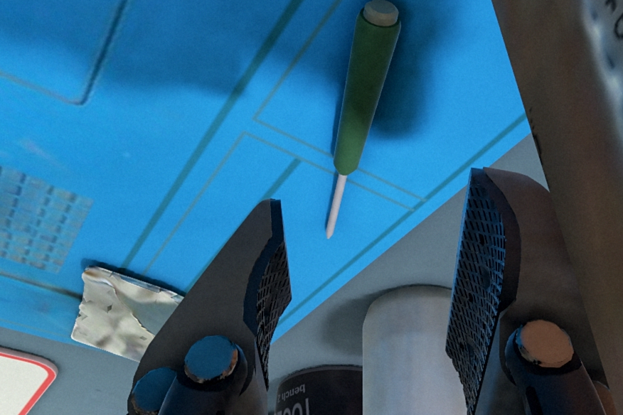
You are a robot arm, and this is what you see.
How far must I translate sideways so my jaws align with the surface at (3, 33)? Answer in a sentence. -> I need to move sideways to line up with the surface at (3, 33), and the move is 0.107 meters to the left.
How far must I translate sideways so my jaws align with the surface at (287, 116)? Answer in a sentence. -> I need to move sideways to line up with the surface at (287, 116), and the move is 0.028 meters to the left.
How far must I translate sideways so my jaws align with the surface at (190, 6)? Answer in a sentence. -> I need to move sideways to line up with the surface at (190, 6), and the move is 0.051 meters to the left.
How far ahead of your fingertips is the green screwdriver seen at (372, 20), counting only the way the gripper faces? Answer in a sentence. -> In the pointing direction, the distance still to close between the jaws and the green screwdriver seen at (372, 20) is 0.033 meters.
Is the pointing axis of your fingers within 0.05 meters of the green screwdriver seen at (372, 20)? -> Yes.
